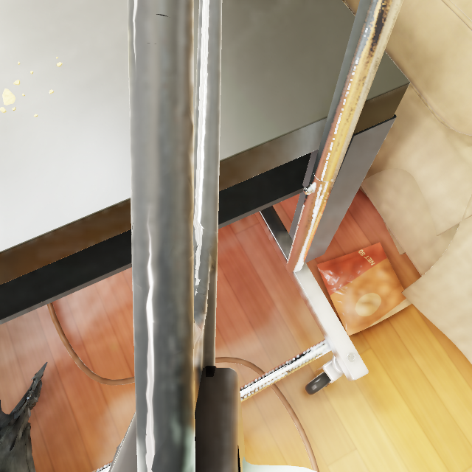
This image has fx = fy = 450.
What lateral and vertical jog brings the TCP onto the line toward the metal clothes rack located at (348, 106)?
89 millimeters right / 95 millimeters up.
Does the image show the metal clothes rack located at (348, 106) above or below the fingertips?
Above.
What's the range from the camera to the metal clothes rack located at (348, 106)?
329 millimeters.
